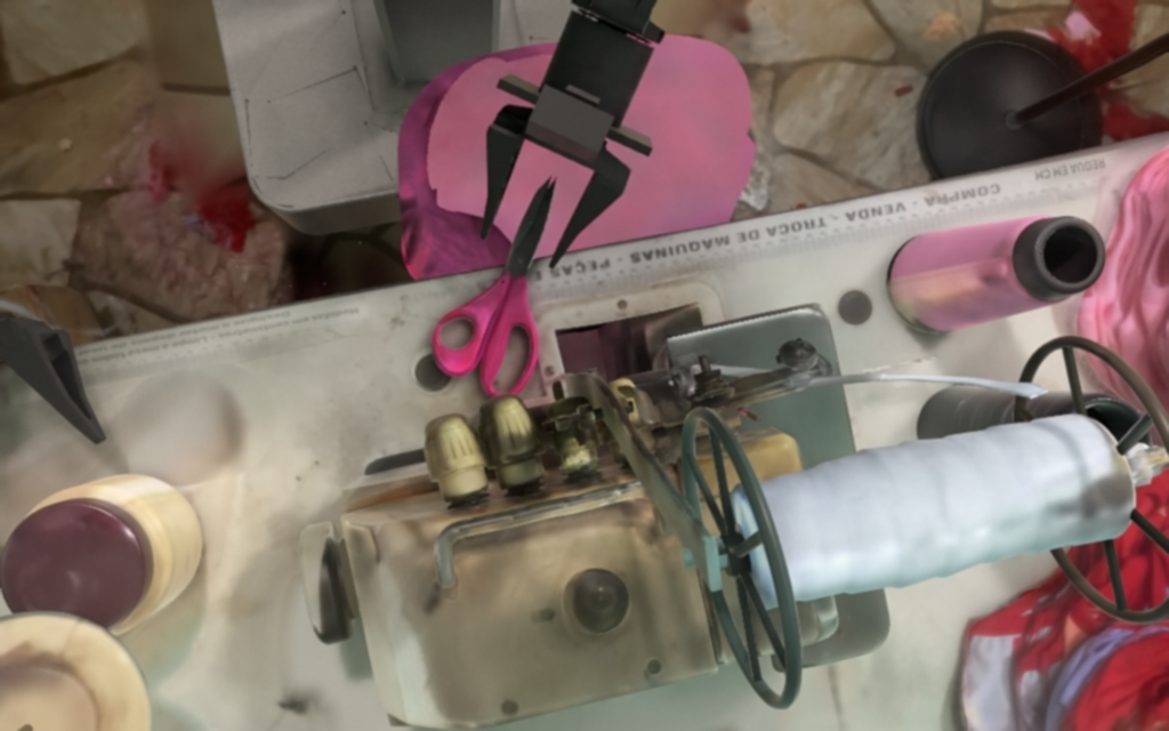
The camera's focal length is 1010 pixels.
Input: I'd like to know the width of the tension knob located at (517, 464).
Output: 3.0 cm.
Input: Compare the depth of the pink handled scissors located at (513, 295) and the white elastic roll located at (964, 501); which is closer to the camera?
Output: The white elastic roll.
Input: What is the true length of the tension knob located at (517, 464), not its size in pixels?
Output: 4.6 cm.
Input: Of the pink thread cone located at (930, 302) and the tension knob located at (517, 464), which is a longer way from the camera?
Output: The pink thread cone.
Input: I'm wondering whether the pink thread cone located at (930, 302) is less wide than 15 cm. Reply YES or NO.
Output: YES.
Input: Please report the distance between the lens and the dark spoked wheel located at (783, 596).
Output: 30.8 cm.
